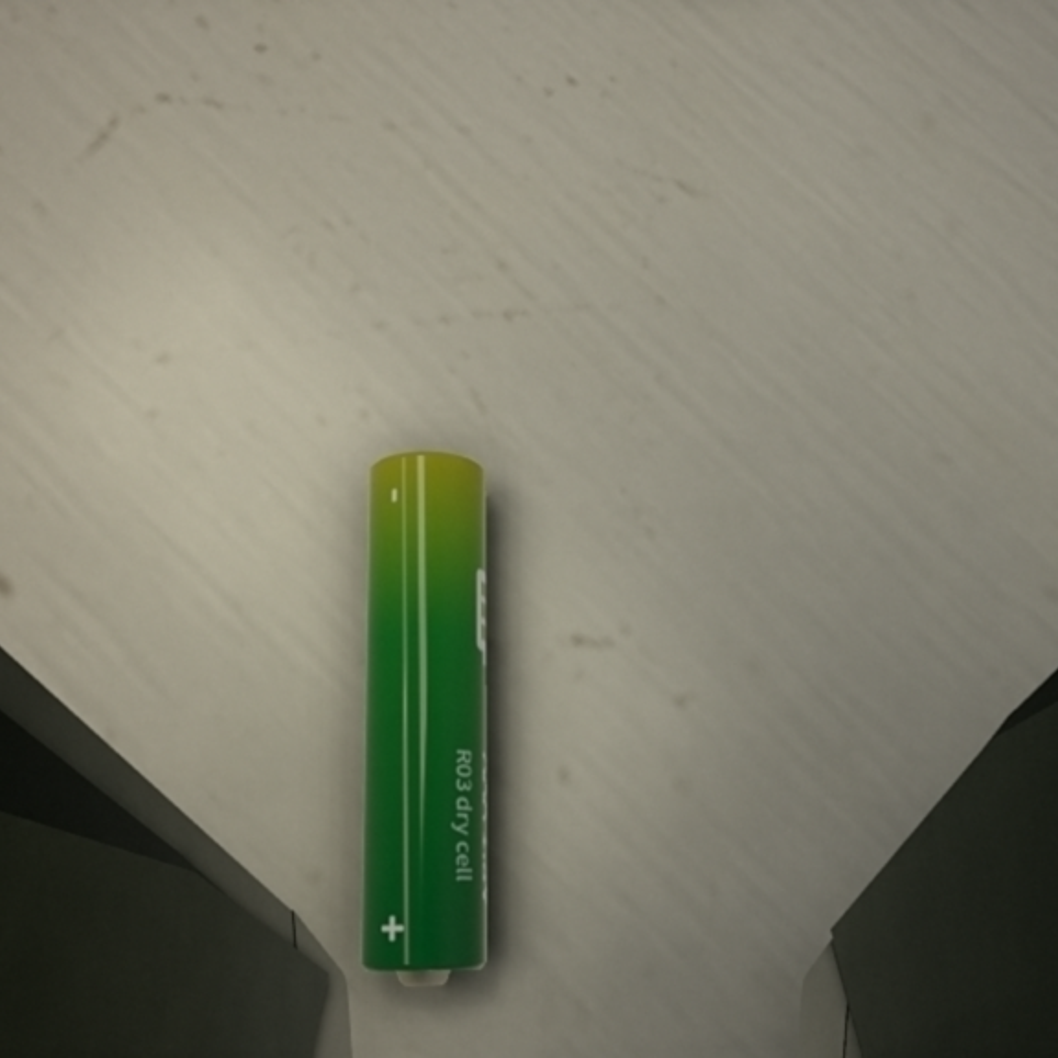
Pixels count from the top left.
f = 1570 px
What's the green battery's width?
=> 1.0 centimeters.
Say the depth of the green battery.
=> 12.6 centimeters.
